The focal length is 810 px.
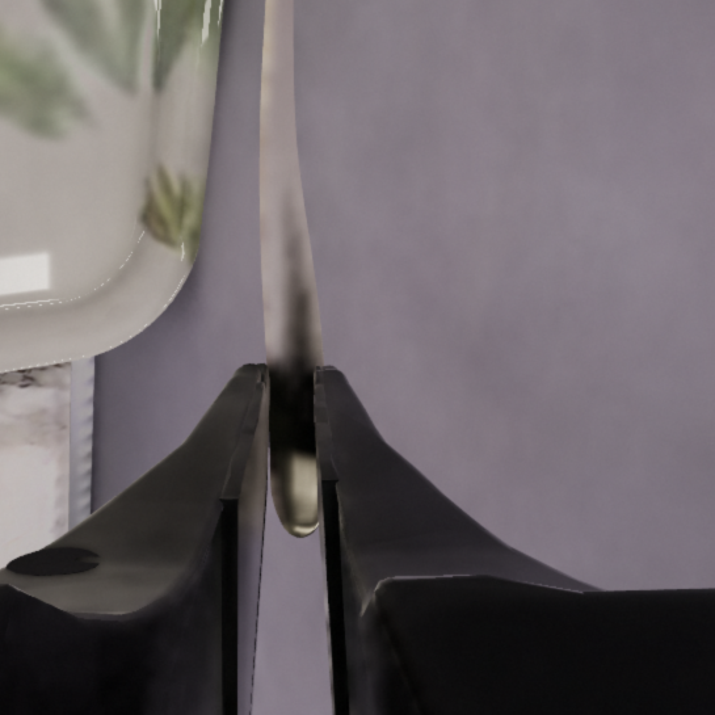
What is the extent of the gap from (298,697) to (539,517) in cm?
13.5

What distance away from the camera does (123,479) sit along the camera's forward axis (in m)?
0.350

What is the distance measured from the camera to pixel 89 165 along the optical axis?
10.19 inches

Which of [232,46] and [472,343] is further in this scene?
[232,46]

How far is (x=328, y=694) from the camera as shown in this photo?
27.7cm

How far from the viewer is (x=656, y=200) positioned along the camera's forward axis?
171mm

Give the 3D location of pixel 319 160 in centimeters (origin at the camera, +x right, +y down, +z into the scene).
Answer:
(-1.1, -5.8, 23.7)

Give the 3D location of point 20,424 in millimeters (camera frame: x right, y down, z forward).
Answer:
(-119, 24, 282)

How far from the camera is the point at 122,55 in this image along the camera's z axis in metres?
0.253

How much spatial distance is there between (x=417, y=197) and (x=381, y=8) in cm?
5.2

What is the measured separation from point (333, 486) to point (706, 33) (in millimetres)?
123

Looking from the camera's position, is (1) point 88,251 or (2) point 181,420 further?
(2) point 181,420

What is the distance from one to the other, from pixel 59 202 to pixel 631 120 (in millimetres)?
176

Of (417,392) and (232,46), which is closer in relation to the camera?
(417,392)

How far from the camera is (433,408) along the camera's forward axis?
0.725ft

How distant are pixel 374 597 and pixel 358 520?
0.051 metres

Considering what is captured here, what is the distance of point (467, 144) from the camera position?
0.201m

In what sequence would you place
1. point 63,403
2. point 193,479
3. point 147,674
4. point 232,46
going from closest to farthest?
1. point 147,674
2. point 193,479
3. point 232,46
4. point 63,403

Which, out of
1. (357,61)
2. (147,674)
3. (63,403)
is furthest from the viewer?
(63,403)

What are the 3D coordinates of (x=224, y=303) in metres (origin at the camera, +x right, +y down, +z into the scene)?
(-0.046, -0.019, 0.277)

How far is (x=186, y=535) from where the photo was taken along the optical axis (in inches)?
3.13

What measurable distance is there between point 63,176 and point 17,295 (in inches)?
1.64

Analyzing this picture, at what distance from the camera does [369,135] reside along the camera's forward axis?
0.731ft
